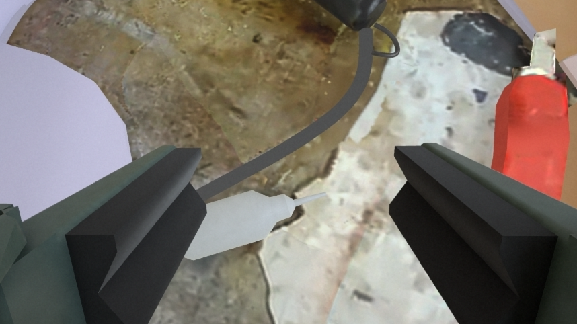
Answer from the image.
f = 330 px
Estimate, in the real 3D scene, the distance from the white glue bottle at (247, 209) to the narrow white sheet at (523, 23). [centimetres] Number only.
=> 20.6
Quick one: the surface at (146, 281) or the narrow white sheet at (523, 23), which is farther out from the camera?
=> narrow white sheet at (523, 23)
If you measured from the camera, would the white glue bottle at (247, 209) or the surface at (17, 171) be closer?
=> white glue bottle at (247, 209)
How far away does the red utility knife at (526, 117) sit from the point where this was shot, in centimetres? Number only.
=> 18.1
For this image, determine the depth of the surface at (115, 156). [centimetres] Number only.
=> 19.5
